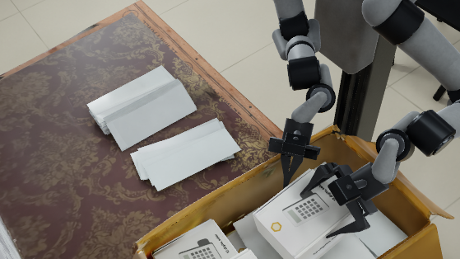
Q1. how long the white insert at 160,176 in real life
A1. It's about 0.8 feet long.

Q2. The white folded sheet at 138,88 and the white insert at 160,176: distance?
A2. About 1.0 feet, straight-line.

